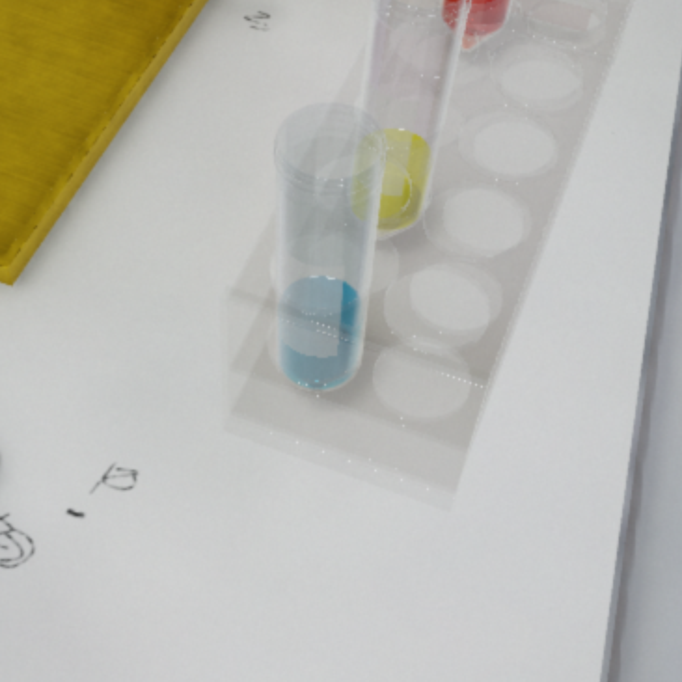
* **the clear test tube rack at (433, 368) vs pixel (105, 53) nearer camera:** the clear test tube rack at (433, 368)
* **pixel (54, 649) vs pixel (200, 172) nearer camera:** pixel (54, 649)
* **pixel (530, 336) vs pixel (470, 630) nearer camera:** pixel (470, 630)
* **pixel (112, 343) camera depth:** 434 millimetres
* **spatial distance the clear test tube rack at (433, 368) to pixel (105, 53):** 247 millimetres
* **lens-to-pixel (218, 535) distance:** 393 millimetres
